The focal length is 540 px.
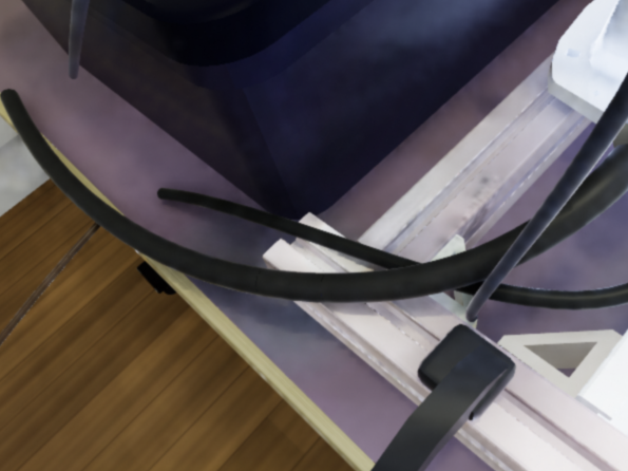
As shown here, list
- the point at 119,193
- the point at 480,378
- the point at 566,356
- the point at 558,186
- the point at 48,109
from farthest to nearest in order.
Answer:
the point at 48,109 → the point at 119,193 → the point at 566,356 → the point at 480,378 → the point at 558,186

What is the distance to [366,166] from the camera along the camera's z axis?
34.8 centimetres

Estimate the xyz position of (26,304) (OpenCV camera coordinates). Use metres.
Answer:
(-0.193, 0.046, 0.359)

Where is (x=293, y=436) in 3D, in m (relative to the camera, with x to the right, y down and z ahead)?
(-0.045, 0.447, 1.194)

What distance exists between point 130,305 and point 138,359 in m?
0.170

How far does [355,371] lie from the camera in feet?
0.944

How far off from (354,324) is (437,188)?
0.306 feet

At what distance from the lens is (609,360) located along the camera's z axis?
234mm

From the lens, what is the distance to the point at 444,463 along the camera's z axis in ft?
0.838

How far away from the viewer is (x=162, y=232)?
1.196ft

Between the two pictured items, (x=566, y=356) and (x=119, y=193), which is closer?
(x=566, y=356)

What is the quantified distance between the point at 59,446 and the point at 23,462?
3.57 inches

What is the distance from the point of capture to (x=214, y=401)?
50.09 inches

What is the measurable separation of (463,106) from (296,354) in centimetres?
21.1

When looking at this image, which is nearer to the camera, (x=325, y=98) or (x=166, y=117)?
(x=325, y=98)

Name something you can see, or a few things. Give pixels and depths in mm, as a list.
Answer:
- loose cord [615, 113]: 120 mm

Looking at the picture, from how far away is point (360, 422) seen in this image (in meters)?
0.272

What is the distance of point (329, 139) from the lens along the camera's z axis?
29.4cm
